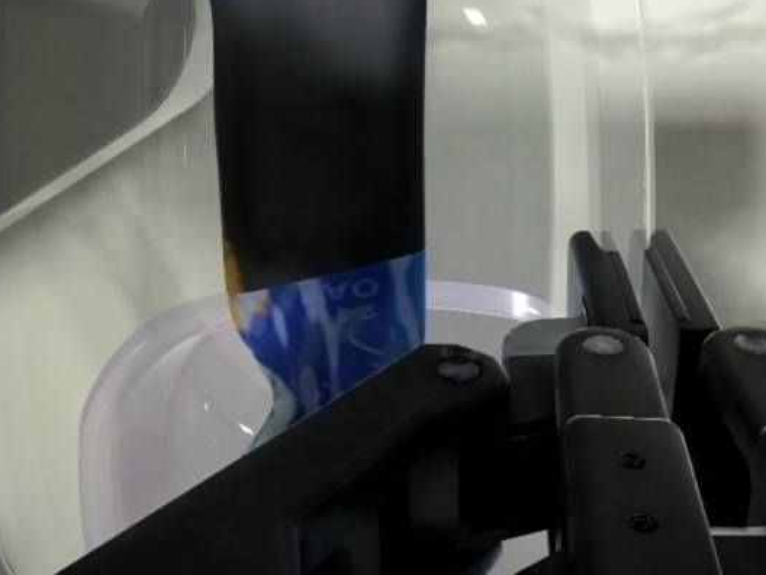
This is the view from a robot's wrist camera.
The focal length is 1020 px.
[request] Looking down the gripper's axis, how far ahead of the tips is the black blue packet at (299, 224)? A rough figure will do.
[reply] 4 cm
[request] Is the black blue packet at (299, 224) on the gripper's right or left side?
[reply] left
